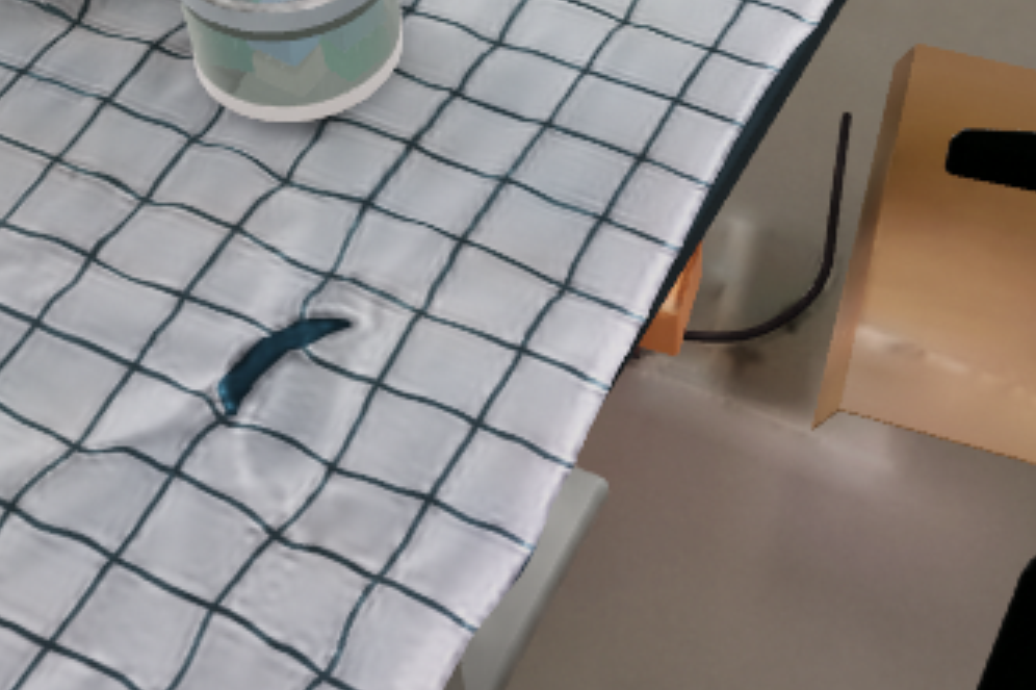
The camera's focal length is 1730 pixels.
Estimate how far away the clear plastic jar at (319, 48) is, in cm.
77.4
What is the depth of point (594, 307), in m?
0.723
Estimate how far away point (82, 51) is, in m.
0.813
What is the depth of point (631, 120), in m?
0.789
